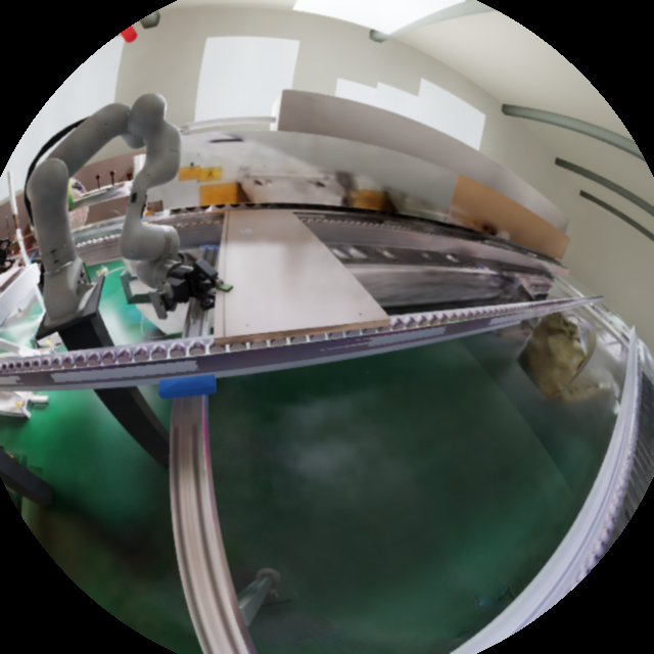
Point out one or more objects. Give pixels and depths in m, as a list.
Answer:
- board [299, 288]: 0.555 m
- roller rail [170, 364]: 0.387 m

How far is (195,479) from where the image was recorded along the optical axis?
32.6cm

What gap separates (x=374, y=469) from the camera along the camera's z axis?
1.130 meters

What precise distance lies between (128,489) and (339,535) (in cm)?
106.5

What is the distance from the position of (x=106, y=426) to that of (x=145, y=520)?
63.6 centimetres

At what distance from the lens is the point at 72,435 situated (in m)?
0.829

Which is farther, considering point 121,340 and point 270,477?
point 121,340

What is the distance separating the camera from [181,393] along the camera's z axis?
17.45 inches

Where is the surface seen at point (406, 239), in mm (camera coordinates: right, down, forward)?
(485, -536, 1403)

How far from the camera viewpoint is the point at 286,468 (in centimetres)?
108.4

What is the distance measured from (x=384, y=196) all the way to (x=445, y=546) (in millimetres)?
2012

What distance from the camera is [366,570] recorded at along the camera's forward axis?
2.296ft

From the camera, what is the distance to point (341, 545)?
800mm

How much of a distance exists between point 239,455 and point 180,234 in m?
1.129

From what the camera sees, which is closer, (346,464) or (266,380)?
(346,464)

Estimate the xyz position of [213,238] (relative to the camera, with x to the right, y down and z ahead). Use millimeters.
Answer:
(-549, -426, 1057)

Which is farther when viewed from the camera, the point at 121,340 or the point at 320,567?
the point at 121,340

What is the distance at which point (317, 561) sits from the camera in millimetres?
727
